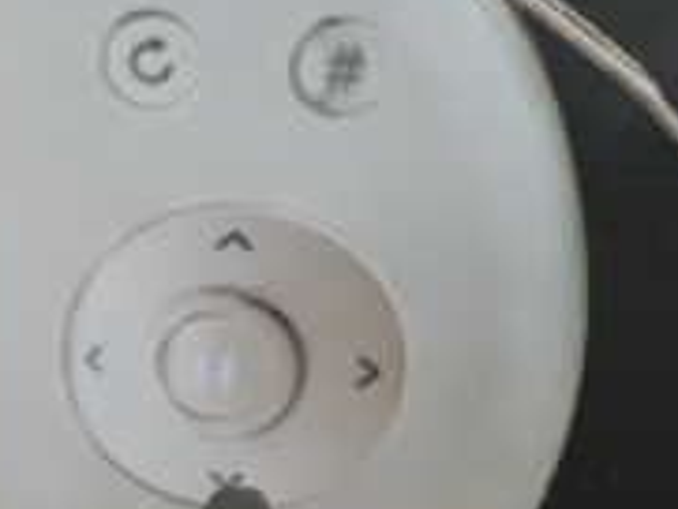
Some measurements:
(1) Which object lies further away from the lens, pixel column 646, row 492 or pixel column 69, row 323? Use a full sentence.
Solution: When pixel column 646, row 492 and pixel column 69, row 323 are compared by camera distance, the farther is pixel column 646, row 492.
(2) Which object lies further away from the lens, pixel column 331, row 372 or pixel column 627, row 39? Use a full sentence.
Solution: When pixel column 331, row 372 and pixel column 627, row 39 are compared by camera distance, the farther is pixel column 627, row 39.
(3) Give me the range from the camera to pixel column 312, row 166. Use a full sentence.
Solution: As far as I can tell, pixel column 312, row 166 is 133 mm from the camera.
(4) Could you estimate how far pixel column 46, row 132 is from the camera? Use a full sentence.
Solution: Along the camera's viewing axis, pixel column 46, row 132 is 130 mm out.
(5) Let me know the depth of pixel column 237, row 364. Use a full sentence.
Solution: The camera sees pixel column 237, row 364 at a depth of 141 mm.
